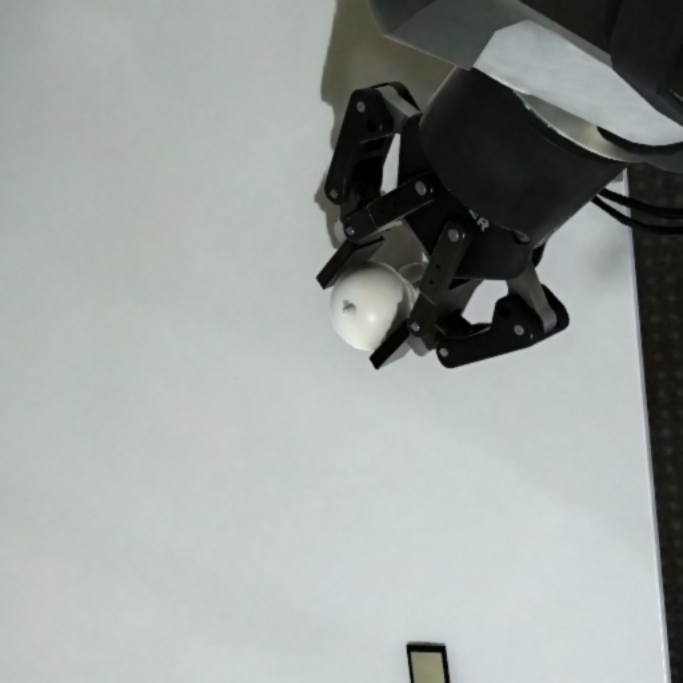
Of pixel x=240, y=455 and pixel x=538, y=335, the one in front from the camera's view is pixel x=538, y=335.
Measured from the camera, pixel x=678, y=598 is 1383 mm away.
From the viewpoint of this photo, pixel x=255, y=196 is 565 mm away.
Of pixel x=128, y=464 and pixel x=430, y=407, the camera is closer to pixel x=430, y=407.
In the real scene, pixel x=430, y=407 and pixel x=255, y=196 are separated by 165 mm, point to point.
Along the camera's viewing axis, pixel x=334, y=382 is 555 mm out.
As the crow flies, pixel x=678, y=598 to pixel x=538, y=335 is 1150 mm.
